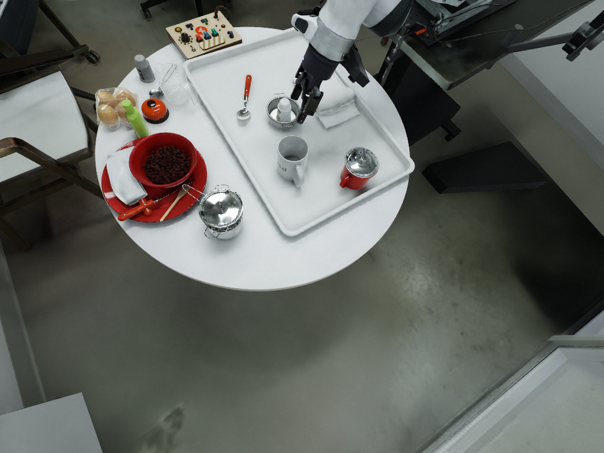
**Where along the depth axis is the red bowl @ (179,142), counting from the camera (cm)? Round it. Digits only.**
80

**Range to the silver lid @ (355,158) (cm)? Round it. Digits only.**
79

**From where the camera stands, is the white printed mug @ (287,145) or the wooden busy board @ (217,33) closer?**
white printed mug

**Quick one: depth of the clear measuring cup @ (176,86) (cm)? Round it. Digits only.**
82

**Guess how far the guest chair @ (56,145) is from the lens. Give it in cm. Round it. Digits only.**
116

